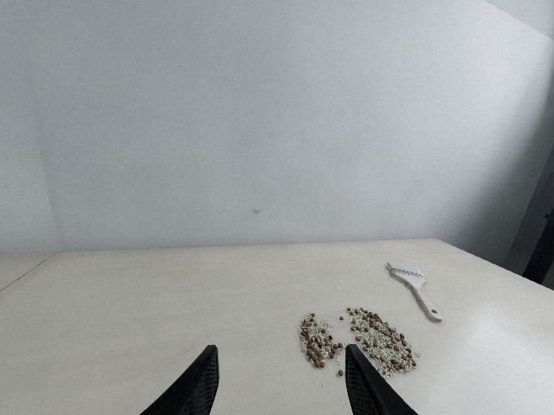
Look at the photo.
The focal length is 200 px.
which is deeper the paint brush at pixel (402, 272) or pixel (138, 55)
the paint brush at pixel (402, 272)
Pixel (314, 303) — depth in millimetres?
455 mm
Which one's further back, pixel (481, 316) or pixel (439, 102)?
pixel (439, 102)
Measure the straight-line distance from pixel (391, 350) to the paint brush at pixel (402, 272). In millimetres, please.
303 mm
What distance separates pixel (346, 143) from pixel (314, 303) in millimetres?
516 mm
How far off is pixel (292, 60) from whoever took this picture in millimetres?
565 mm
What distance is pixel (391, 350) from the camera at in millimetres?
349 mm
